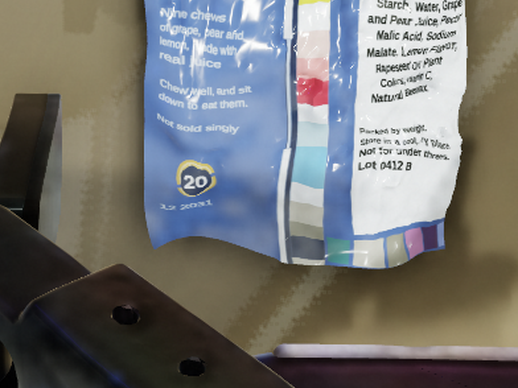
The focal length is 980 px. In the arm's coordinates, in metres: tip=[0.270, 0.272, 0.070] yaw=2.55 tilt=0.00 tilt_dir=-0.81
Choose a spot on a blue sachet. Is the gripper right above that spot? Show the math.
Blue sachet: at (274, 132)
Where the gripper would land: (299, 84)
Offset right in the image ≈ -0.004 m
Offset up in the image ≈ -0.011 m
Image right, in the arm's axes = (cos(yaw), sin(yaw)) = (cos(2.55), sin(2.55)) = (-0.830, 0.558)
Image up, in the arm's axes = (-sin(yaw), cos(yaw)) = (-0.558, -0.830)
Move = offset right × image right + offset up × image up = -0.004 × (-0.830, 0.558) + (-0.011) × (-0.558, -0.830) = (0.009, 0.007) m
Goal = tip + move = (0.270, 0.272) + (0.009, 0.007) = (0.279, 0.279) m
Length of the move = √(0.009² + 0.007²) = 0.011 m
Lined up (within 0.02 m)? 0.011 < 0.02, so yes
